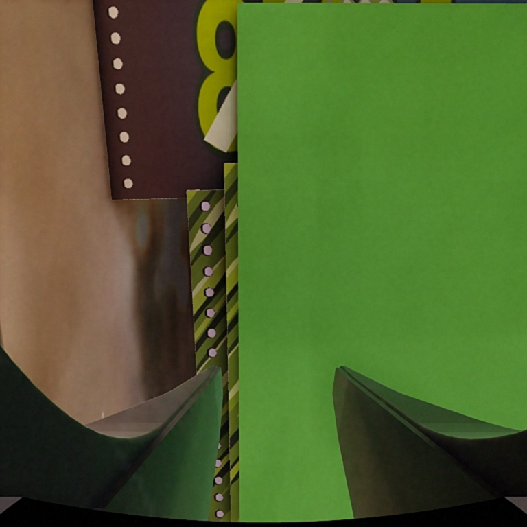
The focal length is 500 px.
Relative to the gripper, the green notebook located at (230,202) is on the left.
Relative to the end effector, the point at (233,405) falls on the left.
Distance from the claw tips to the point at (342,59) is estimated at 9.7 centimetres.
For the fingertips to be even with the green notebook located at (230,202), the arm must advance 5.2 centimetres.
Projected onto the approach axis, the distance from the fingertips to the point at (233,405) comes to 2.1 centimetres.
